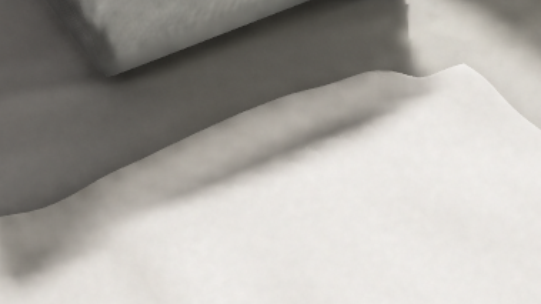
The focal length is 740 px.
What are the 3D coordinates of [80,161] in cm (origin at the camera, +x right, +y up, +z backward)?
(-9.8, -0.5, -38.6)

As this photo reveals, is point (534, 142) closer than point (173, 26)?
Yes

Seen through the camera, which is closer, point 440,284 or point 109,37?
point 440,284

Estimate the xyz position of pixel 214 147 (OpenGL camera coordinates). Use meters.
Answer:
(-0.027, 0.002, -0.366)

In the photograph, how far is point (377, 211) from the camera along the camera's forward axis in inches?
13.72

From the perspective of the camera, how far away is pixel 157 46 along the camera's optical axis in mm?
426

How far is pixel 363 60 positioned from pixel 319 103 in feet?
0.21

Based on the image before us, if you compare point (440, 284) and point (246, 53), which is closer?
point (440, 284)

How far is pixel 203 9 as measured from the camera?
42.4cm

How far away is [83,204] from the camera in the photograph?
346 millimetres

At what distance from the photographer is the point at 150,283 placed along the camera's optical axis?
1.063ft

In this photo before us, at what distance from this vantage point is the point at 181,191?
362mm

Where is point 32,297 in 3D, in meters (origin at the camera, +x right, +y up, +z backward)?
(-0.104, -0.064, -0.325)

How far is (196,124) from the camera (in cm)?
40.2

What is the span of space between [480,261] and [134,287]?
15.5 cm

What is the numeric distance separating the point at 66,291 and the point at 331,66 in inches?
7.78

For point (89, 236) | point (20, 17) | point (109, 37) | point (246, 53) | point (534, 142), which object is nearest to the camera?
point (89, 236)

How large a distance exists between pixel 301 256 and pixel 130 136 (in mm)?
124

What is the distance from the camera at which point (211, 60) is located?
0.44m

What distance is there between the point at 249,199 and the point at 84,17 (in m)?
0.13

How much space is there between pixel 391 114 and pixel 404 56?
5.6 cm

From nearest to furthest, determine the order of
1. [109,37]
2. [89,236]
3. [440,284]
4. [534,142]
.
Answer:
[440,284] → [89,236] → [534,142] → [109,37]

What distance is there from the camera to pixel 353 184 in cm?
36.1
